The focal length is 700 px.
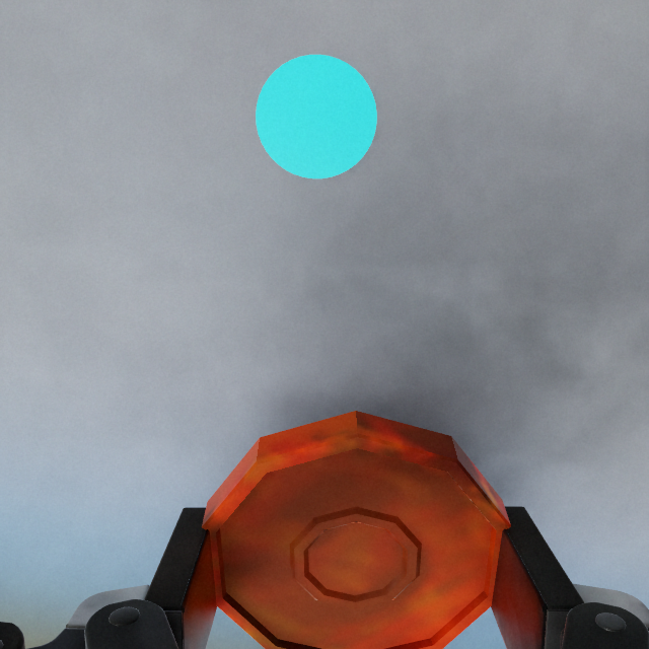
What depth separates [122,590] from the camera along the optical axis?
12.1 cm

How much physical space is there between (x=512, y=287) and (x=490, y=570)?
0.06 meters

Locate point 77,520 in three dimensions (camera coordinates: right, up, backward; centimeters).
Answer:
(-6.5, -5.2, -18.6)

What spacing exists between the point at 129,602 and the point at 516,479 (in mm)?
104

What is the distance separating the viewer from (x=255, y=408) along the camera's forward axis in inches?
6.61

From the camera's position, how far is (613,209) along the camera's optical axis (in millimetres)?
143

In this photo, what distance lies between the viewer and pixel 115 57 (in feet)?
0.43

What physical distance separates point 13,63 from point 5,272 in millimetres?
44

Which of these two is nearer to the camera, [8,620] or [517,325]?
[517,325]

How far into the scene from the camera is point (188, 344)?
160 millimetres

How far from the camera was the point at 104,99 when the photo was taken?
5.33 inches

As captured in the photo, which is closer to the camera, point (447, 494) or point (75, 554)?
point (447, 494)

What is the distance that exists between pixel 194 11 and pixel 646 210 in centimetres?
9.7

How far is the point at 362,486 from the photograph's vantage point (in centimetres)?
13.5

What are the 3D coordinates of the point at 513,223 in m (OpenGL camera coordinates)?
(0.039, 0.021, -0.145)

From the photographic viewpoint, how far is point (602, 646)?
0.320ft
